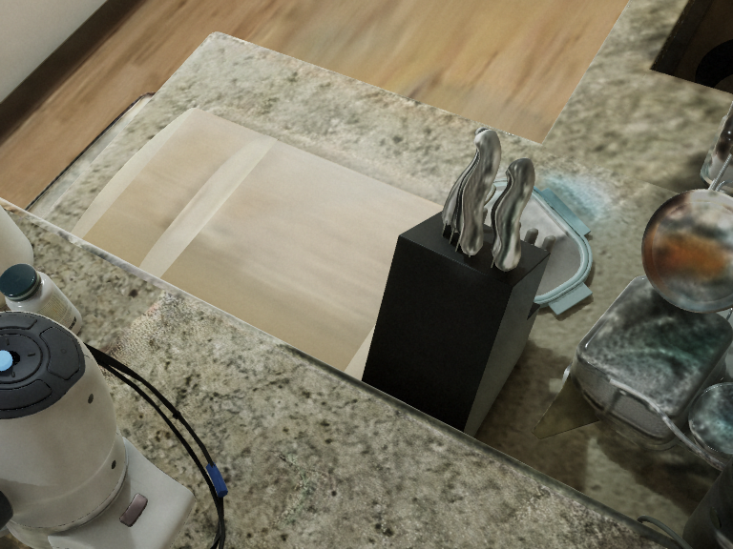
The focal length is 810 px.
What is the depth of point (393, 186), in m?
1.086
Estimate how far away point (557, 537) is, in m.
0.736
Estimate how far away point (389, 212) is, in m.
1.063
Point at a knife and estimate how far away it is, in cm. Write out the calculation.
Pixel: (506, 254)
Opposite edges: (501, 269), (522, 157)
Apparent size = sqrt((522 - 501)^2 + (269 - 157)^2) = 114 px
Real size ≈ 11.1 cm
Distance = focal length * real size / apparent size = 810 * 11.1 / 114 = 78.9 cm
